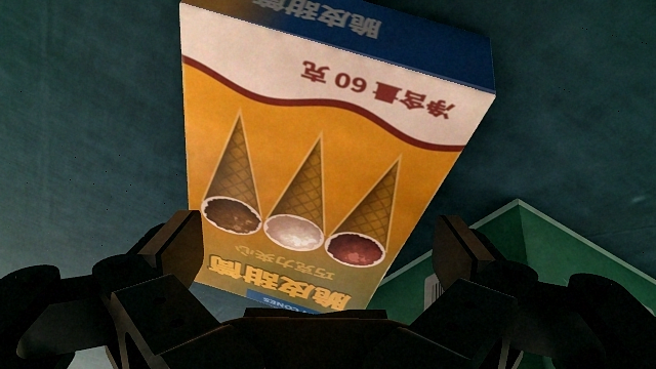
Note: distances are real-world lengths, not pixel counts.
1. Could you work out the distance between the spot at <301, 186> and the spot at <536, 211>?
Estimated: 0.10 m.
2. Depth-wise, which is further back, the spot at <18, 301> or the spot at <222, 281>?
The spot at <222, 281>, by depth.
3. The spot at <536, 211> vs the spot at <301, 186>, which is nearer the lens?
The spot at <301, 186>, it seems.
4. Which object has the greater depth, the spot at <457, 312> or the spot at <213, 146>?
Probably the spot at <213, 146>.
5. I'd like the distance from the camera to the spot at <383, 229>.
Close to 0.15 m.
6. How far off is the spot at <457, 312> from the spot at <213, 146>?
Best guess: 0.09 m.
